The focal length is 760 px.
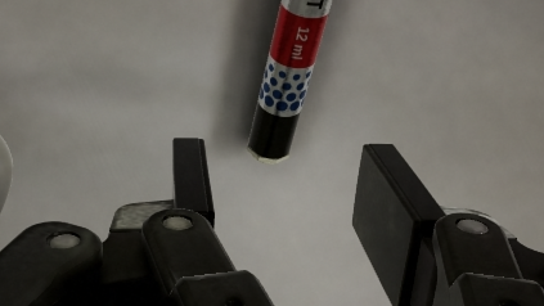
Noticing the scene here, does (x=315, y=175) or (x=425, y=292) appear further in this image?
(x=315, y=175)

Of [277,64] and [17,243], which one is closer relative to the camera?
[17,243]

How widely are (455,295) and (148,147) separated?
18.1 centimetres

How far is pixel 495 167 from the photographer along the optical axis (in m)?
0.31

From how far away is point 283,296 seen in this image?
34.6 centimetres

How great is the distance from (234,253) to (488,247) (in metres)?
0.20

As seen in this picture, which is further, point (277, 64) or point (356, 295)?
point (356, 295)

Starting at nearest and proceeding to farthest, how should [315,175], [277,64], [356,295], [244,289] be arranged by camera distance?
1. [244,289]
2. [277,64]
3. [315,175]
4. [356,295]

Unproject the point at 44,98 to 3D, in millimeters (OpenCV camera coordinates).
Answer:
(-79, -19, 257)

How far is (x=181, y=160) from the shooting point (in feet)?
0.51

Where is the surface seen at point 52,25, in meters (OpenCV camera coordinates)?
(-0.071, -0.041, 0.238)

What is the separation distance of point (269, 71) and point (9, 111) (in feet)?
0.30

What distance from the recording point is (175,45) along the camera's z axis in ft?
0.82

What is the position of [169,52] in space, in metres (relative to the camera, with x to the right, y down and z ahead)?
(-0.034, -0.034, 0.251)

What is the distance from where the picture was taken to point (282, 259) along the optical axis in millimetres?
328

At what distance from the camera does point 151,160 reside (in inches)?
11.09

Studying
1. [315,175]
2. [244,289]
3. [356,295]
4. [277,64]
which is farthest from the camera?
[356,295]

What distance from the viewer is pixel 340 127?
11.13 inches

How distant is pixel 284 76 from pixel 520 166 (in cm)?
11.5

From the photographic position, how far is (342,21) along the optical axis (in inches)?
9.92

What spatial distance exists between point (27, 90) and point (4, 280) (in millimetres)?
159

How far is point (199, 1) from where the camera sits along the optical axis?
9.44 inches

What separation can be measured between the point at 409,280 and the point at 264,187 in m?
0.15
